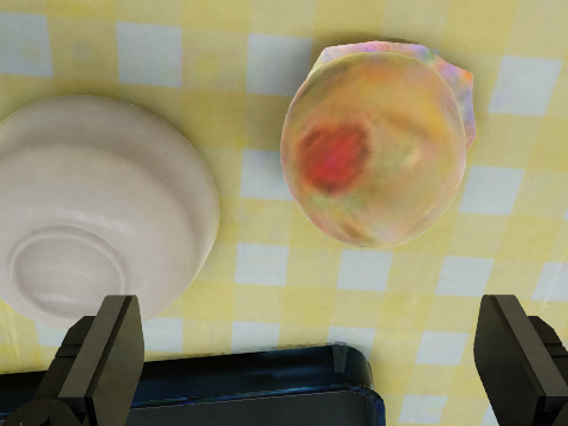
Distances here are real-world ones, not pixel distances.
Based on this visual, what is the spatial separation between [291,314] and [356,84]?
0.16 meters

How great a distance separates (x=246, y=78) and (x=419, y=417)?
0.25m

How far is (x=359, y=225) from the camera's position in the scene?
0.23 metres

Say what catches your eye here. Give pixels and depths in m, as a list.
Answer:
- bowl (70,218): 0.243 m

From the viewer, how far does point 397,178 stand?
21.5cm

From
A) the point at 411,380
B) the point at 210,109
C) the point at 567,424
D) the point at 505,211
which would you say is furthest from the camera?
the point at 411,380

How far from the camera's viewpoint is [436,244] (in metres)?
0.32

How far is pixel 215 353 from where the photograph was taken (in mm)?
359

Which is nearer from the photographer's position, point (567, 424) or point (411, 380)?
point (567, 424)

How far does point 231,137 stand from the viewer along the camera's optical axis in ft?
0.93

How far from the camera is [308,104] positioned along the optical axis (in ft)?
0.74

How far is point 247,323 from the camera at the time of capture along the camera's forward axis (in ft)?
1.14

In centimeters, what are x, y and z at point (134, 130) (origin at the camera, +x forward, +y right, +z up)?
(26.2, -6.4, 3.5)

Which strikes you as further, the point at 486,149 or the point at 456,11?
the point at 486,149

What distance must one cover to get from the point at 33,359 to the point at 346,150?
0.25 meters

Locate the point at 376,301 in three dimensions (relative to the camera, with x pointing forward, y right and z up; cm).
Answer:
(33.9, 5.2, -4.9)

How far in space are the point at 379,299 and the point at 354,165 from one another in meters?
0.14

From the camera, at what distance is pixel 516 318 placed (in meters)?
0.14
